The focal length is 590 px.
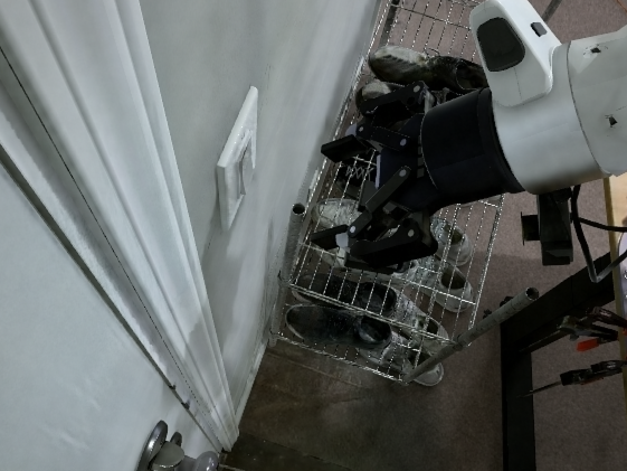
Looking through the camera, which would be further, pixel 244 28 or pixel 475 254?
pixel 475 254

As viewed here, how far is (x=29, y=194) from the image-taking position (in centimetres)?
21.5

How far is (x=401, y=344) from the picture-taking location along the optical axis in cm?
166.3

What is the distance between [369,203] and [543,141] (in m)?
0.136

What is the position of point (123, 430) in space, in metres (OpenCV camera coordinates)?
(-0.150, 0.153, 0.457)

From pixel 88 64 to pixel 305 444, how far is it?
155.0 centimetres

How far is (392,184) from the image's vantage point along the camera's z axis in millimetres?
435

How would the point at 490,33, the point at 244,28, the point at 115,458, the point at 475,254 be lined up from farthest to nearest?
1. the point at 475,254
2. the point at 115,458
3. the point at 244,28
4. the point at 490,33

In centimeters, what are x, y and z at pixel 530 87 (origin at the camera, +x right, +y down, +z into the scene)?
(12.7, -8.7, 34.7)

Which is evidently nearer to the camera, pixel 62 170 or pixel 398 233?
pixel 62 170

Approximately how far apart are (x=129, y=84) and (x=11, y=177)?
5.4 centimetres

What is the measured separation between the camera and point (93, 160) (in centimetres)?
22.4

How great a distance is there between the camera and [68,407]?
322 millimetres

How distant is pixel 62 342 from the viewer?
28.5cm

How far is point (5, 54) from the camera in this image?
0.524ft

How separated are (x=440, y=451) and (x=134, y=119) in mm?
1604

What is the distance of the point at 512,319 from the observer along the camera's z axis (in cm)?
170.7

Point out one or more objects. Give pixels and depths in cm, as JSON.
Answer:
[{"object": "black shoe", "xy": [332, 320], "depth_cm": 152.4}, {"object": "light switch", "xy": [247, 116], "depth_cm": 46.8}, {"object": "wire shelf rack", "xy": [286, 279], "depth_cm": 116.9}]
